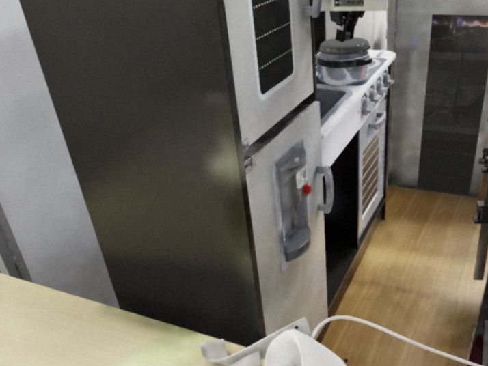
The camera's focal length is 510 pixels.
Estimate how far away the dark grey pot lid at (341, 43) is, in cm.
119.4
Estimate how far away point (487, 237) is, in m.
0.981
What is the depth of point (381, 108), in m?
1.411
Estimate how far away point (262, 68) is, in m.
0.696
